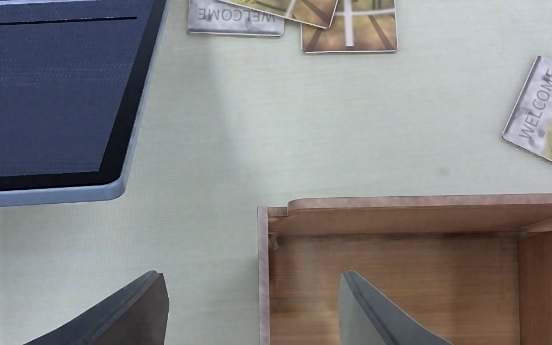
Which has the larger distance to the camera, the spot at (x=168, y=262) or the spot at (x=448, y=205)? The spot at (x=168, y=262)
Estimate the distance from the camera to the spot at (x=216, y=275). 30.9cm
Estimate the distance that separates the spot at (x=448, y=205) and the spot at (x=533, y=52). 20.9cm
